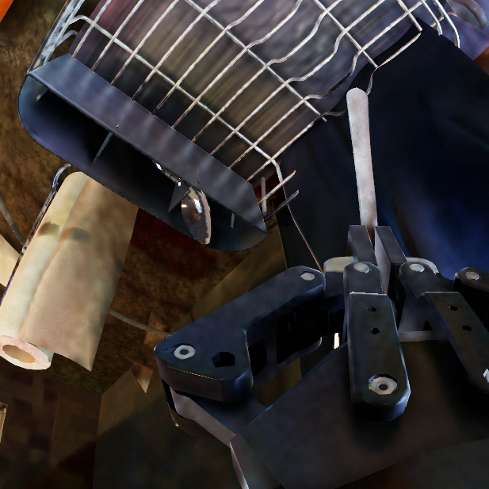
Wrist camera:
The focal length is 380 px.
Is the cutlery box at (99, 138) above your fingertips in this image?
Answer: Yes.
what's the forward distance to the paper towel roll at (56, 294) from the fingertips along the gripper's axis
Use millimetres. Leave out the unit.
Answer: 142
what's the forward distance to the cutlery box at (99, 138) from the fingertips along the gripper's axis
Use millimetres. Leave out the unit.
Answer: 221
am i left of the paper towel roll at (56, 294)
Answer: No.
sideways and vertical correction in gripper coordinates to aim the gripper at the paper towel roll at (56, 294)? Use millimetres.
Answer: left: 296, then down: 133
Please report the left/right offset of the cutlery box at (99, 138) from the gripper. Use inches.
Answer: left: 10
